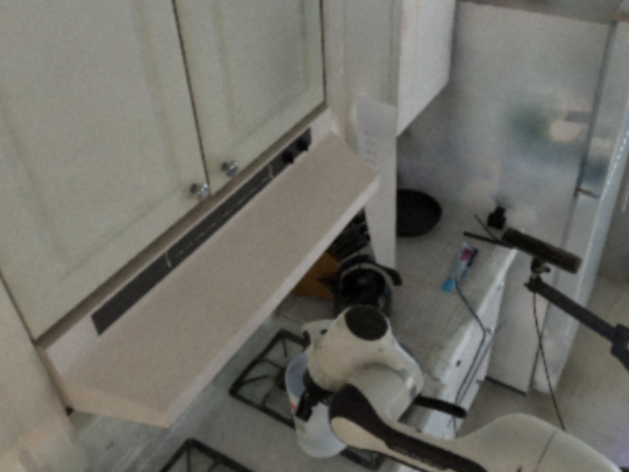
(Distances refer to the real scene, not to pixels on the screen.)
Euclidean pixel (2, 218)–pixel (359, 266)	1.395 m
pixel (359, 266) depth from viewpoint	2.075 m
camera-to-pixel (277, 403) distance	1.742 m
